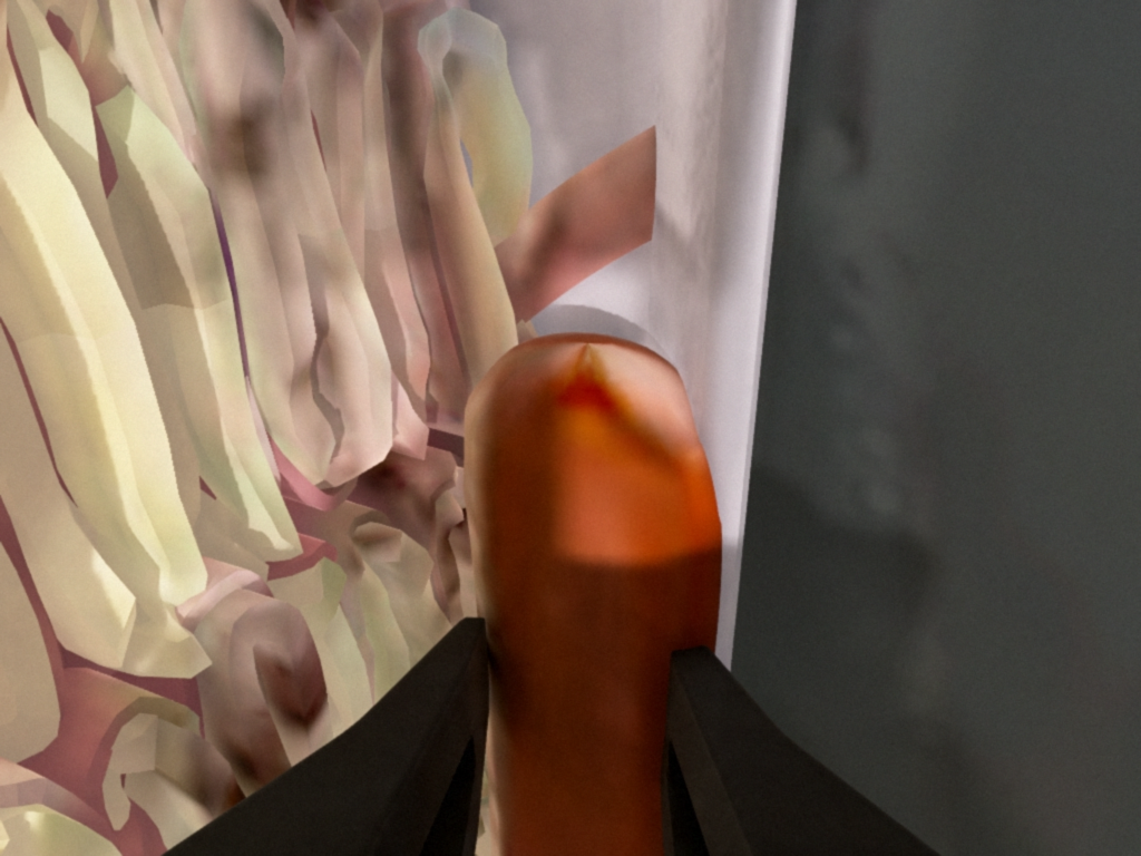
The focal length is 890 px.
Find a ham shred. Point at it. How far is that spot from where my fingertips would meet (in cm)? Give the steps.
Where the fingertips would meet: pixel (573, 657), depth ~ 11.5 cm
Ham shred: pixel (545, 243), depth ~ 11.1 cm
Forward = object depth - fingertip depth = 11.1 - 11.5 = -0.4 cm
Right of the fingertips ~ -0.4 cm
Down from the fingertips ~ -5.3 cm
Total distance = sqrt(forward**2 + right**2 + down**2) = sqrt((-0.4)**2 + (-0.4)**2 + (-5.3)**2) = 5.3 cm
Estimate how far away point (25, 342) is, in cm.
6.8
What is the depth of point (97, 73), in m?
0.08
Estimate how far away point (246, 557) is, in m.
0.09
